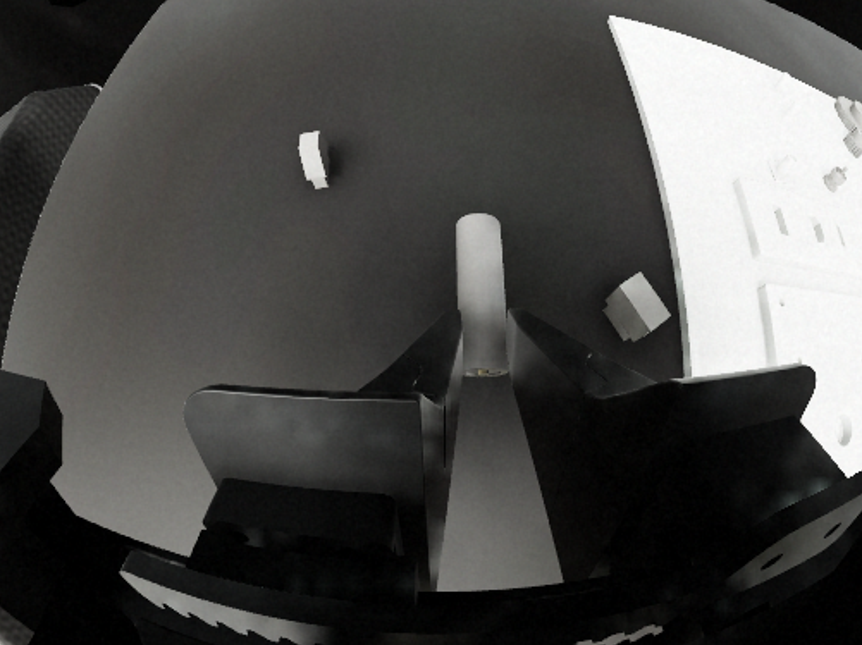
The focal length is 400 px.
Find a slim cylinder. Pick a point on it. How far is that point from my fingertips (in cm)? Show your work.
Where the fingertips would meet: pixel (478, 327), depth ≈ 11.4 cm
Slim cylinder: pixel (477, 248), depth ≈ 12.1 cm
Forward = object depth - fingertip depth = 12.1 - 11.4 = 0.7 cm
Right of the fingertips ≈ 0.0 cm
Down from the fingertips ≈ -2.3 cm
Distance = √(forward² + right² + down²) = √(0.7² + 0.0² + (-2.3)²) = 2.4 cm
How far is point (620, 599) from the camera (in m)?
0.027
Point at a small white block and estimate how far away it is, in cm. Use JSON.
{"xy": [319, 159], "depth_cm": 17.2}
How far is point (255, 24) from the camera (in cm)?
25.6
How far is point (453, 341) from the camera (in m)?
0.085
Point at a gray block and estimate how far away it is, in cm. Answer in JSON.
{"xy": [649, 312], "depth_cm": 13.7}
